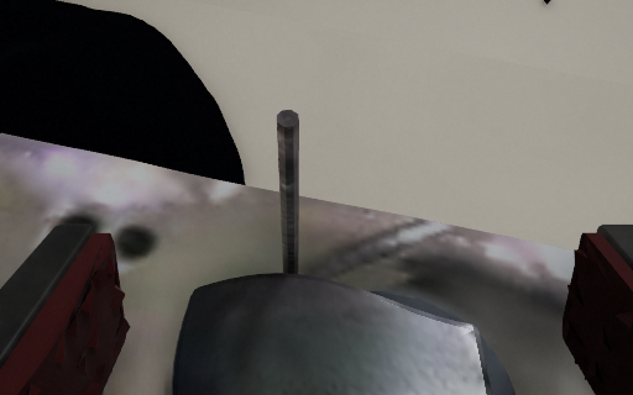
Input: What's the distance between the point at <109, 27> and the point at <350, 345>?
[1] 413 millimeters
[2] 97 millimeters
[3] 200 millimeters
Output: 1
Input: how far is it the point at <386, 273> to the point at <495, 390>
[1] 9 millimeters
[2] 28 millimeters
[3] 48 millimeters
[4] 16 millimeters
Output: 2
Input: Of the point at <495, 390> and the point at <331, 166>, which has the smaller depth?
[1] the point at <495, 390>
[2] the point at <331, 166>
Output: 1
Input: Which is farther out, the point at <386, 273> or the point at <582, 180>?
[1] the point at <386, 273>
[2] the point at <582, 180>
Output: 2
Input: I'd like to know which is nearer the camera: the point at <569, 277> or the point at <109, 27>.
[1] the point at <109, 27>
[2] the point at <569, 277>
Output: 2
